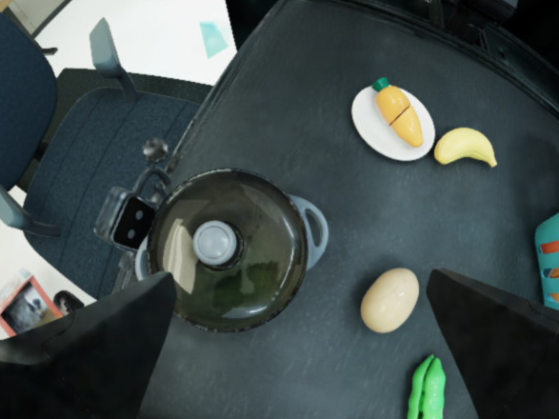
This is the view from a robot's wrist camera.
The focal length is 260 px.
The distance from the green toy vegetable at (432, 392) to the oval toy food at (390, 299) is 10.8 centimeters.
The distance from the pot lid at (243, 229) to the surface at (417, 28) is 41.5 centimeters.
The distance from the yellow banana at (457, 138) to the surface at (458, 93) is 11.4 centimeters.
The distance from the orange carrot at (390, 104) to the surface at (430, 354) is 25.2 centimeters.
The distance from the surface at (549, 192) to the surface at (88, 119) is 102.4 centimeters.
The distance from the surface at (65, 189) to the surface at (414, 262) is 75.2 centimeters.
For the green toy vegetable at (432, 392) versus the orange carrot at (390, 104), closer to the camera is the green toy vegetable.
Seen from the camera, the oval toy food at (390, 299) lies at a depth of 18.0 centimeters.
